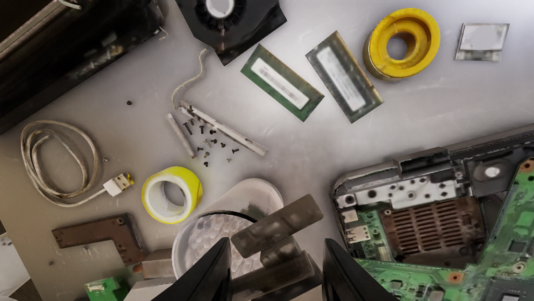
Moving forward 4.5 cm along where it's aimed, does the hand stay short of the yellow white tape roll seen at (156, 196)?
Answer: yes
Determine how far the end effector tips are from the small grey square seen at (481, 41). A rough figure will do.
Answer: about 20 cm
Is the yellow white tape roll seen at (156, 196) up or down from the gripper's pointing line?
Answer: down
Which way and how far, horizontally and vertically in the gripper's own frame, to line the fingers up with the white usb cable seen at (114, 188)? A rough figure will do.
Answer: left 16 cm and down 4 cm
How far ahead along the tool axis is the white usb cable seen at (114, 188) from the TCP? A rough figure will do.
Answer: about 11 cm
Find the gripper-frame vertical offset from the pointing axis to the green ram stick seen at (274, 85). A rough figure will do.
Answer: up 6 cm
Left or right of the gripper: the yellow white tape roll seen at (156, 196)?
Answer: left
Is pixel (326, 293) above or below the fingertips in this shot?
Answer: below
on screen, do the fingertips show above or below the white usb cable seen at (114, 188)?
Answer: below
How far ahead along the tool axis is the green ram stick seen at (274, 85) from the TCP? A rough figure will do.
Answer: about 11 cm
